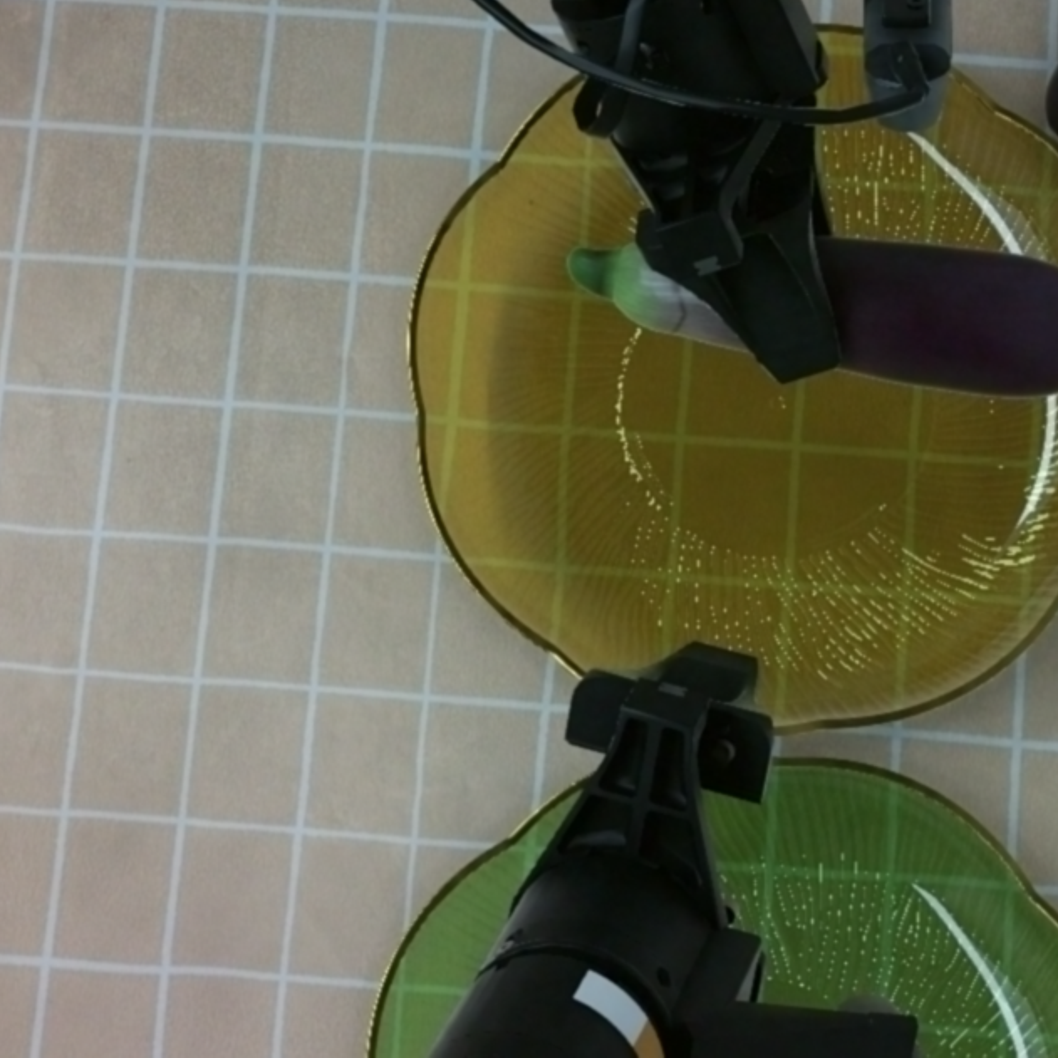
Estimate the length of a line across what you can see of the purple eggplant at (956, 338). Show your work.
Actual size ≈ 4.5 cm
Endpoints: (951, 392), (966, 246)
Size in the image = √((966 − 951)² + (392 − 246)²) = 147 px
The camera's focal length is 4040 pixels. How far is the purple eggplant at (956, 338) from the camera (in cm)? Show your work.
Depth = focal length × actual size / size in the image = 4040 × 4.5 / 147 = 123.7 cm
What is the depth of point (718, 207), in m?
1.159
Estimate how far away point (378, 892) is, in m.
1.340
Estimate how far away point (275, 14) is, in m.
1.428
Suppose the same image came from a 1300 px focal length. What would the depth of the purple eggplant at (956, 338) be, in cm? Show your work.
Depth = focal length × actual size / size in the image = 1300 × 4.5 / 147 = 39.8 cm
